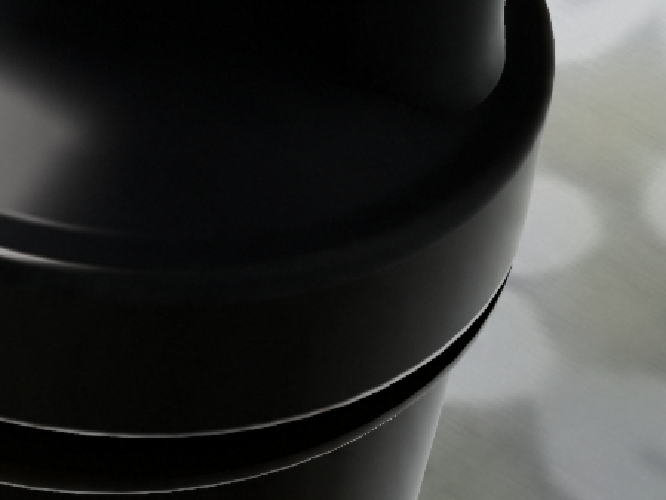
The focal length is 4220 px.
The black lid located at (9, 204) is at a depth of 39.5 cm.
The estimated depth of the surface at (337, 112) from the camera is 40.5 cm.
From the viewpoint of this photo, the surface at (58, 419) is 40.3 cm away.
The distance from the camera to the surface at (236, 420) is 40.7 cm.
